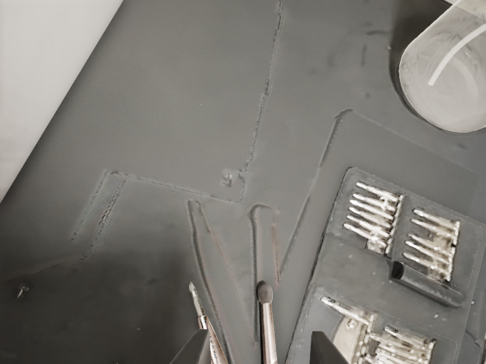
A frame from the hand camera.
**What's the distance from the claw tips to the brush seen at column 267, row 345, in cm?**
11.4 cm

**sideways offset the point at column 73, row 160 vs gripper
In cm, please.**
left 10.2 cm

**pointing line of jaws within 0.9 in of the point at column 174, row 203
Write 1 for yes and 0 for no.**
0

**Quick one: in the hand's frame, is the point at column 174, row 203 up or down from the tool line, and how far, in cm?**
down 1.8 cm

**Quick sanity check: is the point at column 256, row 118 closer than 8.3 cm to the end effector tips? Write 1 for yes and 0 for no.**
0

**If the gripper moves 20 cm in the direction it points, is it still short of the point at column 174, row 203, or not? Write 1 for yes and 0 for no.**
0

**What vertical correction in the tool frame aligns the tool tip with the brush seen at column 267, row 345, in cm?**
down 8.1 cm

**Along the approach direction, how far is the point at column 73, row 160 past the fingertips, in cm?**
12.2 cm

